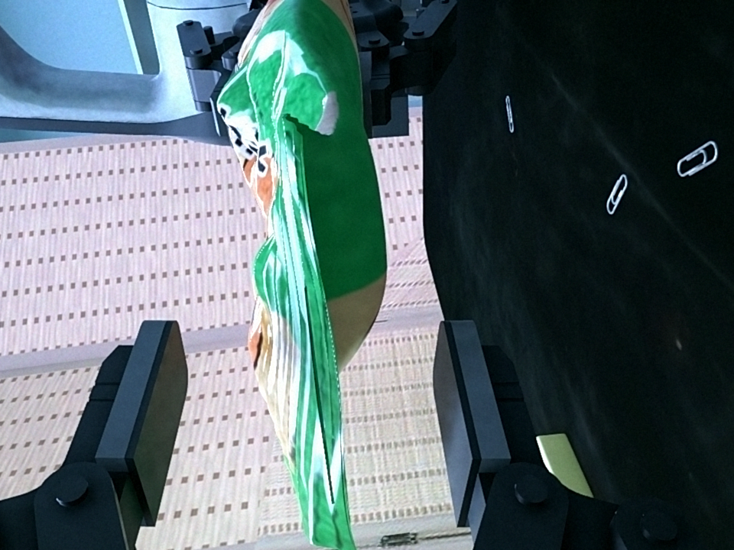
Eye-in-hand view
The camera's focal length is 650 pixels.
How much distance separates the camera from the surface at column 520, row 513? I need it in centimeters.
10.4 centimeters
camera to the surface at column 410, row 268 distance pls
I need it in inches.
52.6 inches
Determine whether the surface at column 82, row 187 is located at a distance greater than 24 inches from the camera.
yes
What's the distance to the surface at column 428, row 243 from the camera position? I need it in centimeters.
99.8 centimeters
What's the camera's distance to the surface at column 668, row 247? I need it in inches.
11.1 inches
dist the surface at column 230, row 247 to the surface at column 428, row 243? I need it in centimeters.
52.4 centimeters
